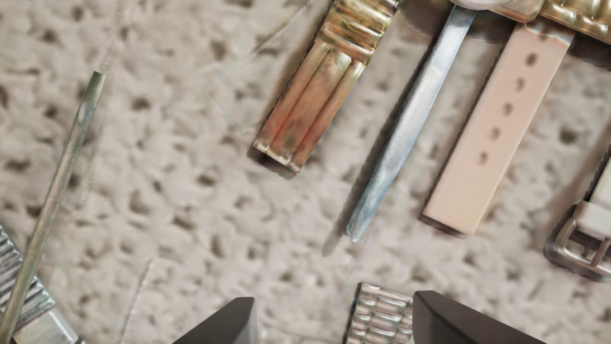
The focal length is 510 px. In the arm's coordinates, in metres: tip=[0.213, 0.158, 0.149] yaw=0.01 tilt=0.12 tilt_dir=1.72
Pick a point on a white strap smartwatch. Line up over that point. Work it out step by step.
White strap smartwatch: at (598, 206)
Where the gripper would land: (325, 254)
Offset right in the picture: about 0.081 m
Offset up in the picture: about 0.013 m
Picture right, in the arm's axes = (cos(yaw), sin(yaw)) = (cos(0.01), sin(0.01)) = (1.000, 0.010)
Picture up, in the arm's axes = (-sin(yaw), cos(yaw)) = (-0.010, 1.000)
Move = offset right * picture right + offset up * picture up = 0.081 * (1.000, 0.010) + 0.013 * (-0.010, 1.000) = (0.081, 0.014) m
New position = tip + move = (0.213, 0.158) + (0.081, 0.014) = (0.294, 0.172) m
Length of the move = sqrt(0.081^2 + 0.014^2) = 0.082 m
Already lined up (within 0.02 m)? 0.082 >= 0.02, so no
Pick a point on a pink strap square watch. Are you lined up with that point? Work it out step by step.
Pink strap square watch: at (516, 77)
Where the gripper would land: (325, 254)
Offset right in the picture: about 0.058 m
Offset up in the picture: about 0.052 m
Picture right, in the arm's axes = (cos(yaw), sin(yaw)) = (cos(0.01), sin(0.01)) = (1.000, 0.010)
Picture up, in the arm's axes = (-sin(yaw), cos(yaw)) = (-0.010, 1.000)
Move = offset right * picture right + offset up * picture up = 0.058 * (1.000, 0.010) + 0.052 * (-0.010, 1.000) = (0.057, 0.053) m
New position = tip + move = (0.213, 0.158) + (0.057, 0.053) = (0.270, 0.211) m
Length of the move = sqrt(0.057^2 + 0.053^2) = 0.078 m
Lined up (within 0.02 m)? 0.078 >= 0.02, so no
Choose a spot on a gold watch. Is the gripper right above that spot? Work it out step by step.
Gold watch: at (309, 93)
Where the gripper would land: (325, 254)
Offset right in the picture: about -0.004 m
Offset up in the picture: about 0.049 m
Picture right, in the arm's axes = (cos(yaw), sin(yaw)) = (cos(0.01), sin(0.01)) = (1.000, 0.010)
Picture up, in the arm's axes = (-sin(yaw), cos(yaw)) = (-0.010, 1.000)
Move = offset right * picture right + offset up * picture up = -0.004 * (1.000, 0.010) + 0.049 * (-0.010, 1.000) = (-0.004, 0.049) m
New position = tip + move = (0.213, 0.158) + (-0.004, 0.049) = (0.209, 0.207) m
Length of the move = sqrt((-0.004)^2 + 0.049^2) = 0.049 m
Lined up (within 0.02 m)? 0.049 >= 0.02, so no
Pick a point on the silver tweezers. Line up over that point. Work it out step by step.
Silver tweezers: at (446, 51)
Where the gripper would land: (325, 254)
Offset right in the picture: about 0.036 m
Offset up in the picture: about 0.060 m
Picture right, in the arm's axes = (cos(yaw), sin(yaw)) = (cos(0.01), sin(0.01)) = (1.000, 0.010)
Picture up, in the arm's axes = (-sin(yaw), cos(yaw)) = (-0.010, 1.000)
Move = offset right * picture right + offset up * picture up = 0.036 * (1.000, 0.010) + 0.060 * (-0.010, 1.000) = (0.035, 0.060) m
New position = tip + move = (0.213, 0.158) + (0.035, 0.060) = (0.248, 0.218) m
Length of the move = sqrt(0.035^2 + 0.060^2) = 0.069 m
Already lined up (within 0.02 m)? 0.069 >= 0.02, so no
